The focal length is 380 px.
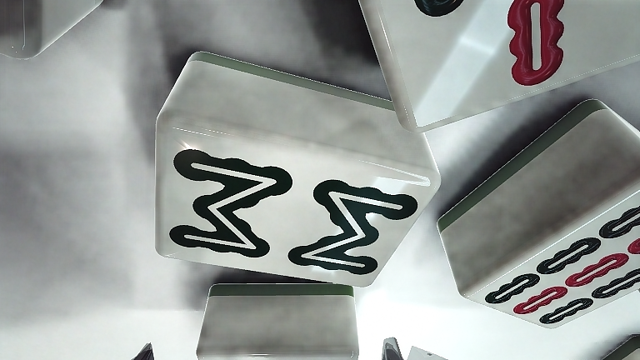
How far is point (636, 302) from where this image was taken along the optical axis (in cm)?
12.8

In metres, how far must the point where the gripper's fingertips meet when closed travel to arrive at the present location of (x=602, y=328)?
0.124

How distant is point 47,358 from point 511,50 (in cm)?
18.8

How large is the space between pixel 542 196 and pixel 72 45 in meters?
0.090

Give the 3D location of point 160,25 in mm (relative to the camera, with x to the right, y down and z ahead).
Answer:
(-27, -26, 64)

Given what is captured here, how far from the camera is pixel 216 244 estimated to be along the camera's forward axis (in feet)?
0.223

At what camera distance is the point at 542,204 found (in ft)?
0.238

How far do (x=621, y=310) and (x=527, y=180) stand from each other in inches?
3.72

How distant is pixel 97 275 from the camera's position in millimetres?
112

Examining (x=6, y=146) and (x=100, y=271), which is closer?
(x=6, y=146)

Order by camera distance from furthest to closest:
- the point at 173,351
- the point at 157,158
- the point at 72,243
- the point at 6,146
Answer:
the point at 173,351, the point at 72,243, the point at 6,146, the point at 157,158

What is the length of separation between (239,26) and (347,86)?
22mm

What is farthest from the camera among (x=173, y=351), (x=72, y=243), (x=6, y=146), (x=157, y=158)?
(x=173, y=351)

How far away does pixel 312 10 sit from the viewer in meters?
0.063

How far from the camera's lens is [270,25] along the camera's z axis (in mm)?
64

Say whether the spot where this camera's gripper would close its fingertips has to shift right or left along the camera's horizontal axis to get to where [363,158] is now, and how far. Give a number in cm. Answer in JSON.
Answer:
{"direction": "right", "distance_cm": 2.0}

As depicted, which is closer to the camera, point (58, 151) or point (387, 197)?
point (387, 197)

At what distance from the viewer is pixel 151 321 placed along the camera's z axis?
131mm

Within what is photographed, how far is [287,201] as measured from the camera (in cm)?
6.1

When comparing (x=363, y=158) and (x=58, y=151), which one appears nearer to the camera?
(x=363, y=158)

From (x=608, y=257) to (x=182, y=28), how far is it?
0.293ft

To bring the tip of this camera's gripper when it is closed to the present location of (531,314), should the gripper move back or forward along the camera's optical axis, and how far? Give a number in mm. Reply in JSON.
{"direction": "back", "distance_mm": 17}

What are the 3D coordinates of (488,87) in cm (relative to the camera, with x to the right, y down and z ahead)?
(2.1, -1.2, 4.8)

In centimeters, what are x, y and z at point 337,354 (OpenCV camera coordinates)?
(0.5, 4.6, 10.1)

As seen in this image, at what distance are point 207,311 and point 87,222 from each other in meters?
0.040

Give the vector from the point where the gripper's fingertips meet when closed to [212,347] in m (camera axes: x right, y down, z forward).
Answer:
(-0.015, -0.008, -0.004)

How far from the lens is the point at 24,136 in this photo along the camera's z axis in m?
0.078
